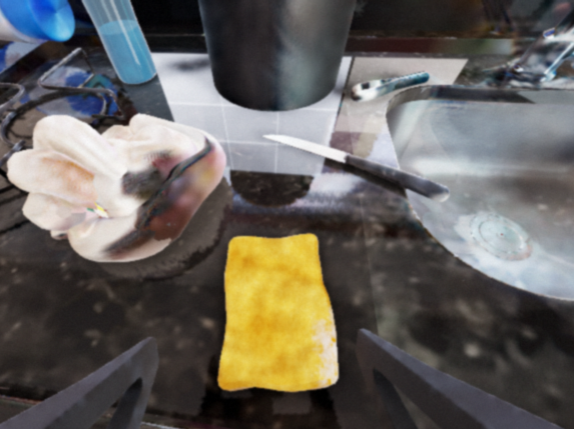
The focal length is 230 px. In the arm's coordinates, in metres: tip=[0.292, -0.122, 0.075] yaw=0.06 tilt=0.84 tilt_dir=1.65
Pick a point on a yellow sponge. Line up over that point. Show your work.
Yellow sponge: at (276, 303)
Going straight down, the gripper lands at: (260, 352)
Offset right in the picture ~ 0.013 m
Offset up in the picture ~ 0.028 m
Picture right, in the arm's axes = (cos(yaw), sin(yaw)) = (cos(0.06), sin(0.06)) = (0.998, 0.060)
Picture up, in the arm's axes = (-sin(yaw), cos(yaw)) = (-0.060, 0.998)
Move = offset right * picture right + offset up * picture up = 0.013 * (0.998, 0.060) + 0.028 * (-0.060, 0.998) = (0.011, 0.029) m
New position = tip + move = (0.292, -0.122) + (0.011, 0.029) = (0.303, -0.093) m
Length of the move = sqrt(0.011**2 + 0.029**2) = 0.031 m
Already lined up (within 0.02 m)? 0.031 >= 0.02, so no
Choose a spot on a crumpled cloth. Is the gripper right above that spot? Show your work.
Crumpled cloth: at (145, 162)
Going straight down, the gripper lands at: (260, 352)
Offset right in the picture ~ -0.076 m
Offset up in the picture ~ 0.116 m
Picture right, in the arm's axes = (cos(yaw), sin(yaw)) = (cos(0.06), sin(0.06)) = (0.998, 0.060)
Picture up, in the arm's axes = (-sin(yaw), cos(yaw)) = (-0.060, 0.998)
Move = offset right * picture right + offset up * picture up = -0.076 * (0.998, 0.060) + 0.116 * (-0.060, 0.998) = (-0.083, 0.111) m
New position = tip + move = (0.292, -0.122) + (-0.083, 0.111) = (0.209, -0.011) m
Length of the move = sqrt((-0.083)**2 + 0.111**2) = 0.139 m
Lined up (within 0.02 m)? 0.139 >= 0.02, so no
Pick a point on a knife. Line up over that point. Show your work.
Knife: at (438, 194)
Going straight down, the gripper lands at: (260, 352)
Offset right in the picture ~ 0.168 m
Offset up in the picture ~ 0.120 m
Picture right, in the arm's axes = (cos(yaw), sin(yaw)) = (cos(0.06), sin(0.06)) = (0.998, 0.060)
Picture up, in the arm's axes = (-sin(yaw), cos(yaw)) = (-0.060, 0.998)
Move = offset right * picture right + offset up * picture up = 0.168 * (0.998, 0.060) + 0.120 * (-0.060, 0.998) = (0.160, 0.130) m
New position = tip + move = (0.292, -0.122) + (0.160, 0.130) = (0.452, 0.008) m
Length of the move = sqrt(0.160**2 + 0.130**2) = 0.206 m
Already lined up (within 0.02 m)? 0.206 >= 0.02, so no
